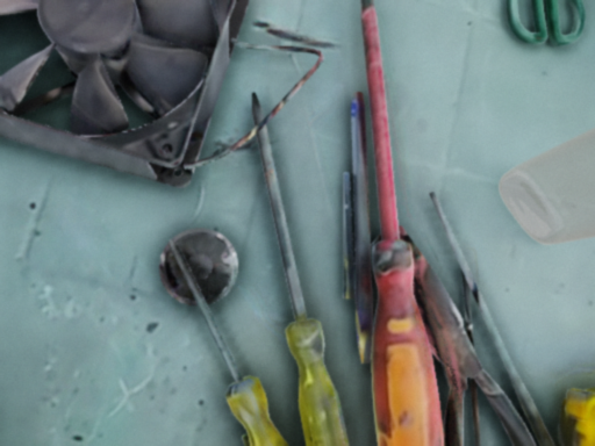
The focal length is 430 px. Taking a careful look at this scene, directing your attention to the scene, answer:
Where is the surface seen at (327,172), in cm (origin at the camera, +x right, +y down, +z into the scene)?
(1.6, -2.7, 23.1)

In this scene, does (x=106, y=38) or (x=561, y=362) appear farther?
(x=561, y=362)

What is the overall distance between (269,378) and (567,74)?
252 mm

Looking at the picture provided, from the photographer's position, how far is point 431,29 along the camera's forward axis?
257 millimetres

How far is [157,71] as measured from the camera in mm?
201

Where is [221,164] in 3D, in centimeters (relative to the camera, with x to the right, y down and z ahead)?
(-4.0, -3.1, 22.4)

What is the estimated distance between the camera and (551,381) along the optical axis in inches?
8.95

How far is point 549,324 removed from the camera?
0.233 metres

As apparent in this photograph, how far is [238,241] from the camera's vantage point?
218 millimetres

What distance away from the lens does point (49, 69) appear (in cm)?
22.0

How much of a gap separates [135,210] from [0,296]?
71 mm

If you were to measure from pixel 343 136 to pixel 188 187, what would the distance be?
8.8 cm

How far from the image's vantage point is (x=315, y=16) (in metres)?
0.247

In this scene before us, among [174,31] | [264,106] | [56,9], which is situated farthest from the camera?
[264,106]

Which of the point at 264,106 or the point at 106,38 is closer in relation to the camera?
the point at 106,38

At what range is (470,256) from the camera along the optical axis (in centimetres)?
23.4

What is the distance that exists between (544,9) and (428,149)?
127 mm
